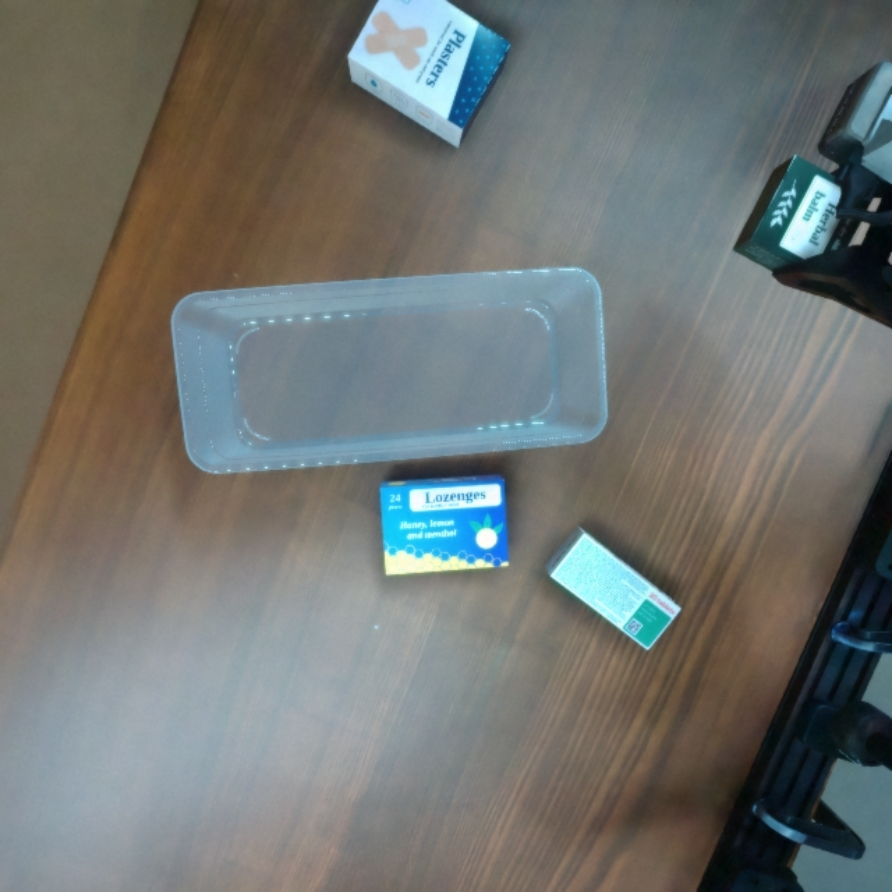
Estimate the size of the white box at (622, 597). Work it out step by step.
Actual size ≈ 12.2 cm
Edge pixels: (560, 548), (664, 629)
Apparent size = √((664 - 560)² + (629 - 548)²) = 132 px
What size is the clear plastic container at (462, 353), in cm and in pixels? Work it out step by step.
Actual size ≈ 32.3 cm
Edge pixels: (178, 385), (604, 352)
Apparent size = √((604 - 178)² + (385 - 352)²) = 427 px
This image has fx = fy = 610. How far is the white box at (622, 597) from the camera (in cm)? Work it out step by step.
Distance = focal length × actual size / apparent size = 610 × 12.2 / 132 = 56.4 cm
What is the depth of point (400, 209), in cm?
53.6
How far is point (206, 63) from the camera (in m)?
0.515
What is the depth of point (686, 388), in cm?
56.7
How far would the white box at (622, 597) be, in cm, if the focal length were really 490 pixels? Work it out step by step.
Distance = focal length × actual size / apparent size = 490 × 12.2 / 132 = 45.3 cm
